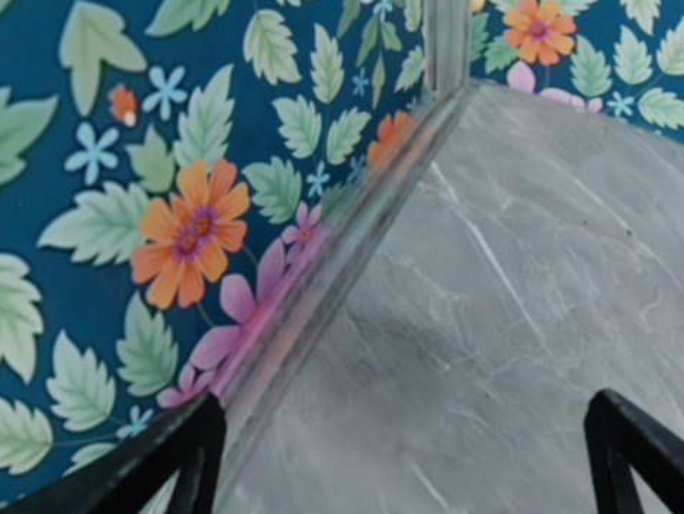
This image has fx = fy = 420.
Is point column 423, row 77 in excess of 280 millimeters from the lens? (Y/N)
Y
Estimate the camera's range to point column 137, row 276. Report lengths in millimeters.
230
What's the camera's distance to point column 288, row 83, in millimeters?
289
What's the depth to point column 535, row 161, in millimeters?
350
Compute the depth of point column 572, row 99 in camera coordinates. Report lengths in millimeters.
424
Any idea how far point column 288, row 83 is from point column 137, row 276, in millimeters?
170
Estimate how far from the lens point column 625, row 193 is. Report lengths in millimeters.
312
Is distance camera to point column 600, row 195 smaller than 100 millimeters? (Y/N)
N
